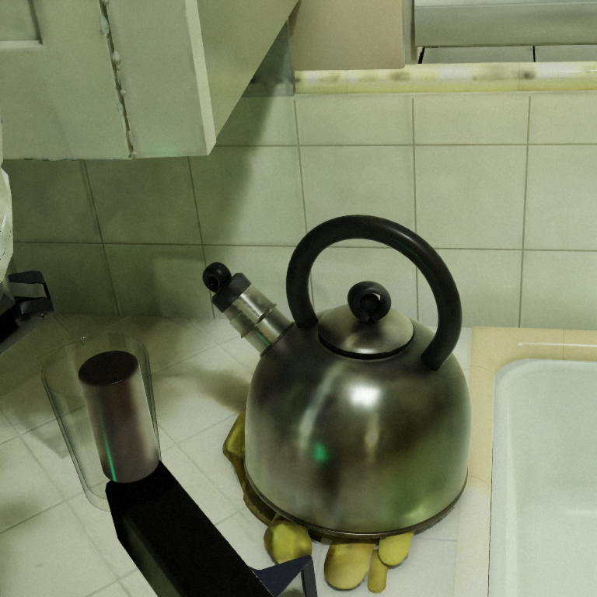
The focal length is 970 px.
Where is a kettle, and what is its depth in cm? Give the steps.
Pixel: (353, 432)
Opposite edges: (357, 214), (357, 537)
Apparent span = 537 − 214 = 323 px
True span ≈ 24.7 cm
Depth = focal length × true span / apparent span = 970 × 24.7 / 323 = 74.2 cm
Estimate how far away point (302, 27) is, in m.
0.861
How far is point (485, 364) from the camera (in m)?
0.945
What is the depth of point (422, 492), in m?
0.741
